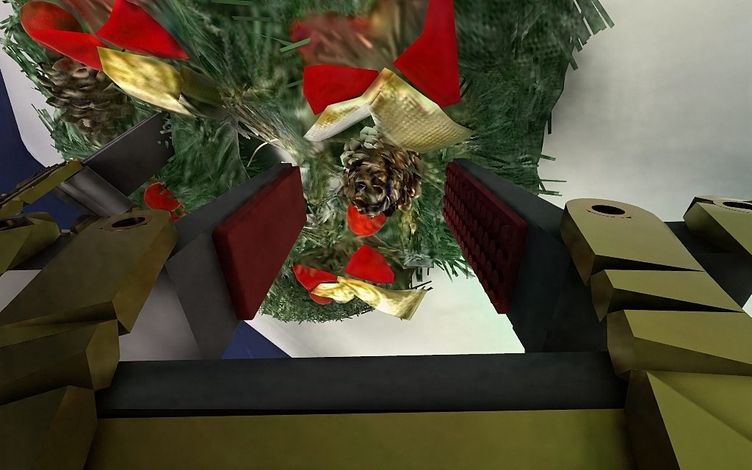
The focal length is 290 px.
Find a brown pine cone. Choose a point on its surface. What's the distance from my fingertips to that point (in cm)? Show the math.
Where the fingertips would meet: at (373, 190), depth ≈ 10.8 cm
Brown pine cone: at (377, 188), depth ≈ 11.4 cm
Ahead = object depth - fingertip depth = 11.4 - 10.8 = 0.6 cm
Right of the fingertips ≈ 0.2 cm
Down from the fingertips ≈ -0.2 cm
Distance = √(ahead² + right² + down²) = √(0.6² + 0.2² + (-0.2)²) = 0.7 cm
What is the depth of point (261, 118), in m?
0.153
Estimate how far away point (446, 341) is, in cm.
29.8
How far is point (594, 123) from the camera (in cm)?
14.7
